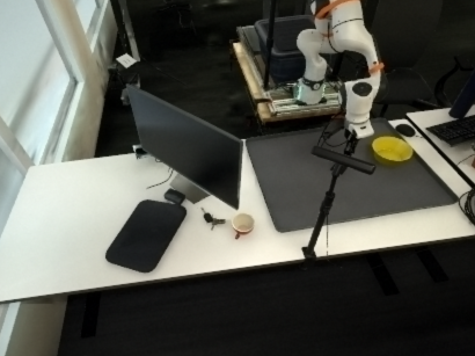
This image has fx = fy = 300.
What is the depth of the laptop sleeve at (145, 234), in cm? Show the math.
Real size: about 33.8 cm
Opposite edges: (126, 267), (164, 202)
Size in pixels = sqrt((164 - 126)^2 + (267 - 202)^2) = 75 px
Depth = focal length * real size / size in pixels = 300 * 33.8 / 75 = 135.2 cm
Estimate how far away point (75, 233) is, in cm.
132.0
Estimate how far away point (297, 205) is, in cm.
133.2
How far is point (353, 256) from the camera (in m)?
1.948
